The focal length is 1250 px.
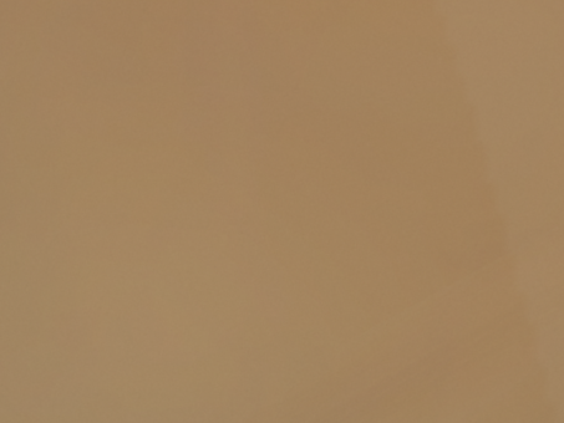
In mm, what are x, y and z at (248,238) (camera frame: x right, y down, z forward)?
(-8, 6, 288)

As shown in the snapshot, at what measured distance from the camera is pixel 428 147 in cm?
31.7

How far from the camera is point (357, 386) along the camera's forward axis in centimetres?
27.1

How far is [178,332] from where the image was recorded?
27.0 cm

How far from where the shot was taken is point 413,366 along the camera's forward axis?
10.92 inches

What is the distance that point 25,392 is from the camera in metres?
0.253

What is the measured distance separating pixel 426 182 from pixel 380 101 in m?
0.027

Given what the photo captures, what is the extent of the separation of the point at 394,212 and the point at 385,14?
67 mm

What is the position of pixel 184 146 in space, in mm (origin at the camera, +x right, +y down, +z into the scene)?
(-23, -16, 300)

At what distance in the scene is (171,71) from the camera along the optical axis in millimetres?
314

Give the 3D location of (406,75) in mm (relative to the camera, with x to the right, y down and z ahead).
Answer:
(32, -35, 330)

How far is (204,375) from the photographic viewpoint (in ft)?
0.869

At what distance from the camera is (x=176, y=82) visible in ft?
1.023

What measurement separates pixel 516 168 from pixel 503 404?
68 millimetres

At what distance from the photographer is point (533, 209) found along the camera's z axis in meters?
0.312
